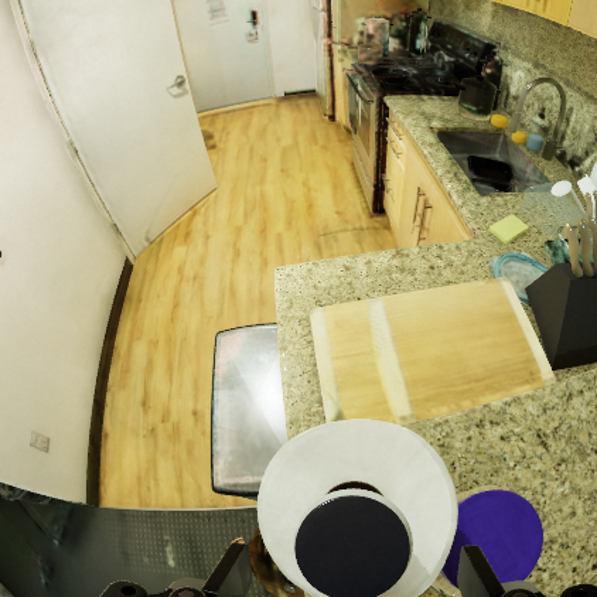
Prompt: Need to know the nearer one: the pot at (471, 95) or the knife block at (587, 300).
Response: the knife block

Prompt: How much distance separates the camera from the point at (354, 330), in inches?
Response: 27.6 inches

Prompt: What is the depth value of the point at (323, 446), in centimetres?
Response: 22.2 centimetres

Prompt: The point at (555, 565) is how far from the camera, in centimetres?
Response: 29.2 centimetres

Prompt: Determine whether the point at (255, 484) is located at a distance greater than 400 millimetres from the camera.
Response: yes

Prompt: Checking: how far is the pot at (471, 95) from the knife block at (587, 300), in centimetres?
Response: 114.9 centimetres

